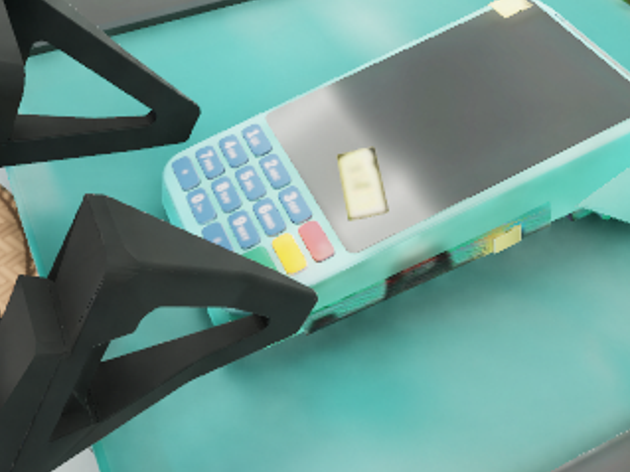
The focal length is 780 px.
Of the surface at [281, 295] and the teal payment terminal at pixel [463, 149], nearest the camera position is the surface at [281, 295].
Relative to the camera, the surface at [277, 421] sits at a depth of 22 cm.
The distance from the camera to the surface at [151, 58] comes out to 34 cm.
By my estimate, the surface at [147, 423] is 22 cm from the camera.
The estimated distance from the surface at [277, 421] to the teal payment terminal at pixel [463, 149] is 10 cm.
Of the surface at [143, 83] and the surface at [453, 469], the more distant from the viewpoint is the surface at [143, 83].
